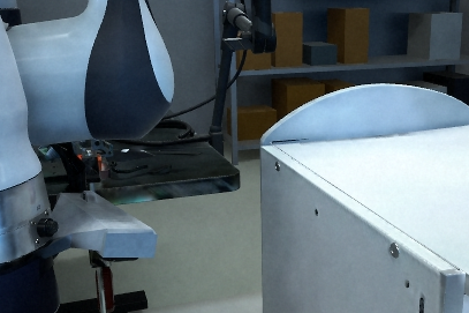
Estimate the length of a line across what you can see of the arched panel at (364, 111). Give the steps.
Real span ≈ 5.3 cm
Opposite edges: (361, 85), (368, 136)
Apparent span = √((368 - 361)² + (136 - 85)²) = 51 px
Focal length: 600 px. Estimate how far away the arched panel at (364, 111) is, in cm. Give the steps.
Depth = focal length · real span / apparent span = 600 · 5.3 / 51 = 62.4 cm
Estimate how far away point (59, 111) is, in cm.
43.6
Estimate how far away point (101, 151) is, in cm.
78.1
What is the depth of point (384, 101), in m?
0.611
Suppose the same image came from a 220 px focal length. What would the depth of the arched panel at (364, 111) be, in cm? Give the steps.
Depth = focal length · real span / apparent span = 220 · 5.3 / 51 = 22.9 cm
